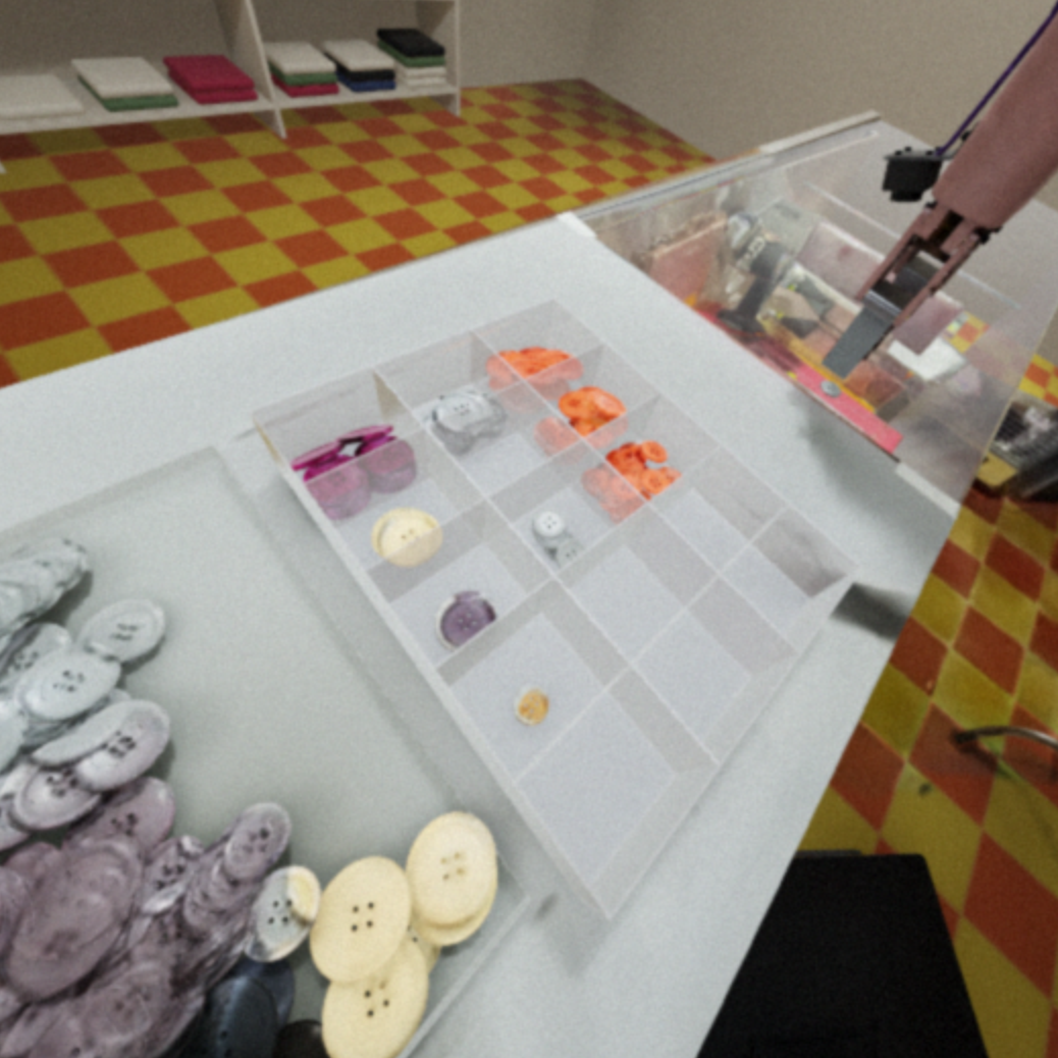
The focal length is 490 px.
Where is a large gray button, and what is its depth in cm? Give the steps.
Location: (107, 630)
Opposite edges: (95, 613), (156, 643)
Apparent size = sqrt((156 - 95)^2 + (643 - 613)^2) = 68 px
True size ≈ 2.7 cm
Depth = focal length * true size / apparent size = 490 * 2.7 / 68 = 19.5 cm
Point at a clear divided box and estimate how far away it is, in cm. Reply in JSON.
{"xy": [596, 637], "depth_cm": 19.7}
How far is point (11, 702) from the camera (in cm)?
16.6
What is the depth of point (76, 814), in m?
0.152
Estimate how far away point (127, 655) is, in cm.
18.6
